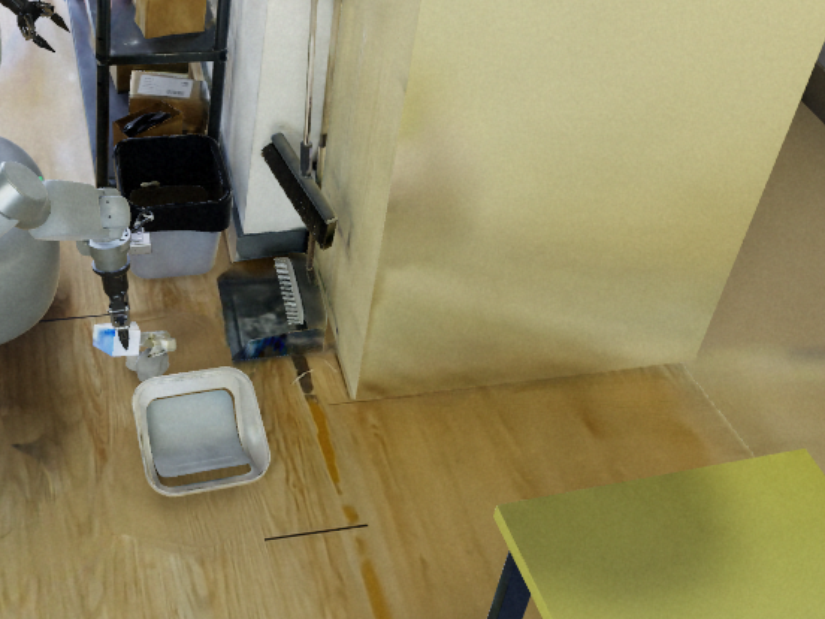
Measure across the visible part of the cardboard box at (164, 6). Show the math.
True size ≈ 15.9 cm
Endpoints: (136, 10), (206, 1)
Size in pixels = √((206 - 136)² + (10 - 1)²) = 71 px
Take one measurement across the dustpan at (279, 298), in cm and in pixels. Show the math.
True size ≈ 22.8 cm
Endpoints: (223, 308), (321, 292)
Size in pixels = √((321 - 223)² + (308 - 292)²) = 99 px
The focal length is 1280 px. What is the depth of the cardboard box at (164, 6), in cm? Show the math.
Distance from the camera = focal length × true size / size in pixels = 1280 × 15.9 / 71 = 286.6 cm
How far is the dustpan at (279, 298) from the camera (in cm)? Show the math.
Distance from the camera = focal length × true size / size in pixels = 1280 × 22.8 / 99 = 294.8 cm
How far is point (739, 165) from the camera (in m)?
2.482
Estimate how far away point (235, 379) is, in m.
2.574
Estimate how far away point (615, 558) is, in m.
1.530
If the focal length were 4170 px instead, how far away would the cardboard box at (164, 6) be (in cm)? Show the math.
Distance from the camera = focal length × true size / size in pixels = 4170 × 15.9 / 71 = 933.8 cm
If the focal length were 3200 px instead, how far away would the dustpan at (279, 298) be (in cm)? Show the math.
Distance from the camera = focal length × true size / size in pixels = 3200 × 22.8 / 99 = 737.0 cm
